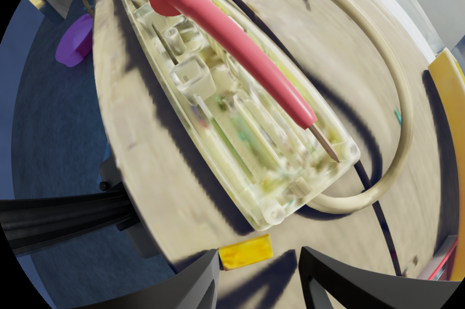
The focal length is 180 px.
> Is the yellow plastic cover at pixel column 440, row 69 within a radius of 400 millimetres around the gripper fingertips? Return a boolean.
True
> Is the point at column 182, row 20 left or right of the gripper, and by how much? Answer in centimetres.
To line the gripper up with the point at column 182, row 20, it needs to move 4.8 centimetres to the left.
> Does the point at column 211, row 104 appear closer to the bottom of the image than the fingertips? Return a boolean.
False.
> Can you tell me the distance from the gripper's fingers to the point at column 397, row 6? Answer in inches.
The point at column 397, row 6 is located 13.2 inches from the end effector's fingertips.
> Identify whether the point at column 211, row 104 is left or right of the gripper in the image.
Relative to the end effector, the point at column 211, row 104 falls on the left.
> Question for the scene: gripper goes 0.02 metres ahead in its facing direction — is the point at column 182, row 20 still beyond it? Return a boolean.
True
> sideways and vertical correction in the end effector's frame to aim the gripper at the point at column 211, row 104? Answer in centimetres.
To center the point at column 211, row 104 on the tool axis, the gripper moves 2.3 centimetres to the left and 7.2 centimetres up.
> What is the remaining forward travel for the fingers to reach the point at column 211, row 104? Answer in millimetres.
The along-axis distance from the fingertips to the point at column 211, row 104 works out to 19 millimetres.
